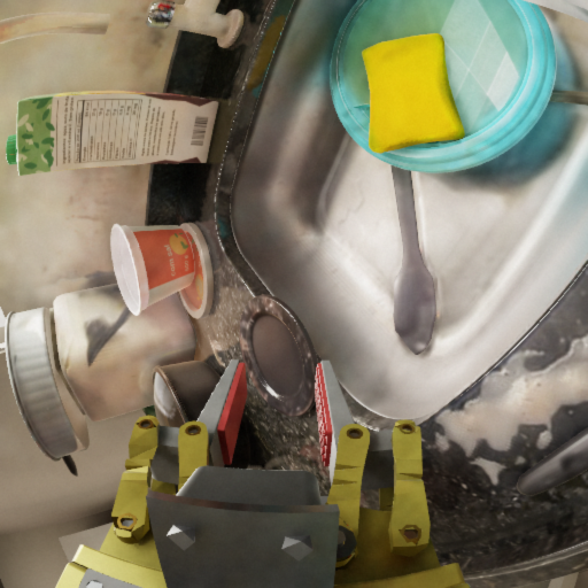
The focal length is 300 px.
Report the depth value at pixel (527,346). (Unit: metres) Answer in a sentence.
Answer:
Relative to the camera, pixel (527,346) sits at a depth of 0.104 m.
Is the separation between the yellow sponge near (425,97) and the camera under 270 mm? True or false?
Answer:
true
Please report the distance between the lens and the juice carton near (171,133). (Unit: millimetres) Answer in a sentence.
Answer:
From where the picture was taken, the juice carton near (171,133) is about 259 mm away.
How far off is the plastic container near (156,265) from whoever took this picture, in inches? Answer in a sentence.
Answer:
The plastic container near (156,265) has a depth from the camera of 12.8 in.
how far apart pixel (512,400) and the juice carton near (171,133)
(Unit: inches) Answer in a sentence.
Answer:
Between pixel (512,400) and the juice carton near (171,133), the distance is 13.7 in.
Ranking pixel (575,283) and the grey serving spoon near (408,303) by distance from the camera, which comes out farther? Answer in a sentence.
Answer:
Seen from the camera, of pixel (575,283) and the grey serving spoon near (408,303) the further one is the grey serving spoon near (408,303).
